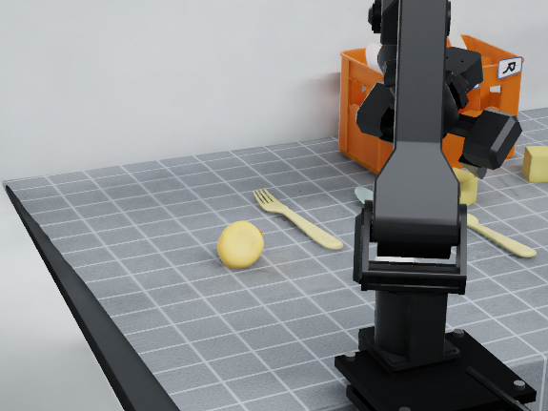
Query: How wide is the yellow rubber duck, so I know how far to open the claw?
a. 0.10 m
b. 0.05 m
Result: b.
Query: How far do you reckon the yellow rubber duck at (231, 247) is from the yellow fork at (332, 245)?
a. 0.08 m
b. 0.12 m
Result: b.
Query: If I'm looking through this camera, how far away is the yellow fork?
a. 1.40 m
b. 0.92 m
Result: a.
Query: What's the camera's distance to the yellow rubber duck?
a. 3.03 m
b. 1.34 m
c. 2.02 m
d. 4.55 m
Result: b.
